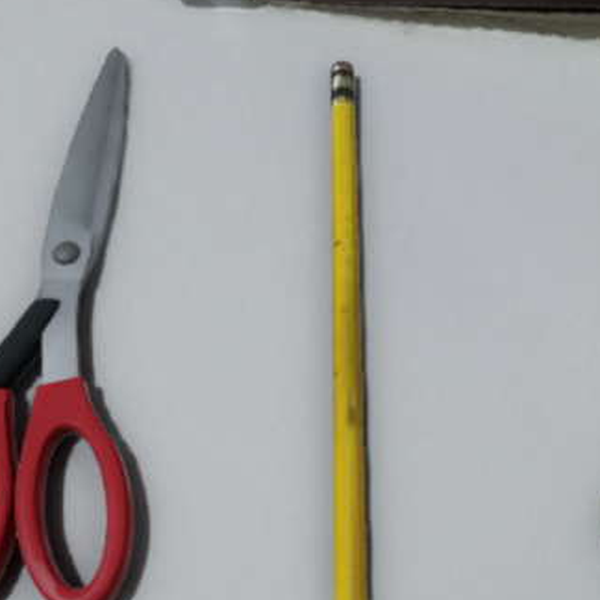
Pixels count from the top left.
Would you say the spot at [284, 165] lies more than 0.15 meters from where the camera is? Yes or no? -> Yes
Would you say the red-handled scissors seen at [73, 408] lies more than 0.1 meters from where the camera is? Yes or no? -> Yes
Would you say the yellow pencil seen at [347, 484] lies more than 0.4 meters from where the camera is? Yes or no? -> No
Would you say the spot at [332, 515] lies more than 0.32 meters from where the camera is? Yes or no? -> No
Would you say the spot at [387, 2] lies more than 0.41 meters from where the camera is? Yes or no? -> No
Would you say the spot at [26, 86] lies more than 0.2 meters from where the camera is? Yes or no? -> Yes
